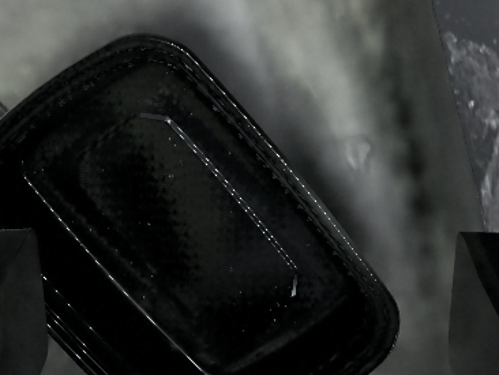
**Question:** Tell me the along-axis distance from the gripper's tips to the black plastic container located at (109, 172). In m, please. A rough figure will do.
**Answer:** 0.32

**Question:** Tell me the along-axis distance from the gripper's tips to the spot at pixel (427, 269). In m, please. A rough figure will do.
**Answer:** 0.31

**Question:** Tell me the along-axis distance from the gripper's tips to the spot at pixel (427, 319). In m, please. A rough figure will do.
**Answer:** 0.32

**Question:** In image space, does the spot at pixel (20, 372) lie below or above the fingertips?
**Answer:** below

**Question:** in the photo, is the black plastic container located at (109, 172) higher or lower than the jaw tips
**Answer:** higher

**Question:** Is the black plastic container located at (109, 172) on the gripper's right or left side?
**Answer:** left

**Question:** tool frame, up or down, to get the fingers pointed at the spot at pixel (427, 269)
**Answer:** down

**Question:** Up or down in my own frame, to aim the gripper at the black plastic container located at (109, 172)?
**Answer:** down

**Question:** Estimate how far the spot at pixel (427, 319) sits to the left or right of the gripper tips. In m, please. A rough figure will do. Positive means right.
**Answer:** 0.10

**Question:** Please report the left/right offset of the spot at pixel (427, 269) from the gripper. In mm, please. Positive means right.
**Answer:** 95

